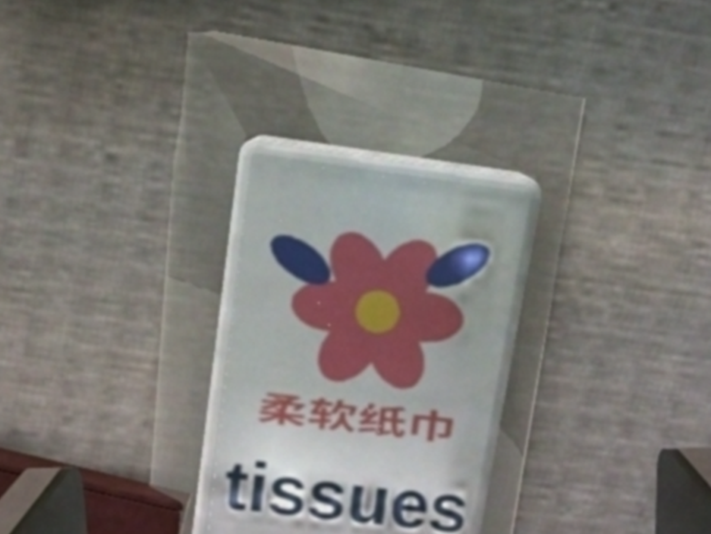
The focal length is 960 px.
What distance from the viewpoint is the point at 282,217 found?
21.8 centimetres

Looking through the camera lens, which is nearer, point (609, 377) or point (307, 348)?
point (307, 348)

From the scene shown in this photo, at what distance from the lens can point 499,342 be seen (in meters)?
0.22

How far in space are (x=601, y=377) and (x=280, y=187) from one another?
0.10m

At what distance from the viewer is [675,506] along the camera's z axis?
135 mm

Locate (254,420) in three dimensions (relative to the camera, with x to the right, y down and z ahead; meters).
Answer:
(-0.024, 0.036, 0.227)

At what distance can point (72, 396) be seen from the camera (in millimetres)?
249

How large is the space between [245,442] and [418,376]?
0.144ft

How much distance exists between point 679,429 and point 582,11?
0.11 meters

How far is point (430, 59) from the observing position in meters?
0.23

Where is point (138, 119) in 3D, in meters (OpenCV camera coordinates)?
(-0.052, -0.036, 0.232)

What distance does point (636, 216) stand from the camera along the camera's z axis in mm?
237

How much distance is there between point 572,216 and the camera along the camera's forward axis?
9.34 inches

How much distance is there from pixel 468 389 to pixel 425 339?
0.02m

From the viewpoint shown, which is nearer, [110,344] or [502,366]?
[502,366]

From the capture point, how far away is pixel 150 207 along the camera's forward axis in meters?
0.24

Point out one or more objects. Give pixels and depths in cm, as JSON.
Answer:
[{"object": "white packet", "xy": [326, 371], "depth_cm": 22.5}]
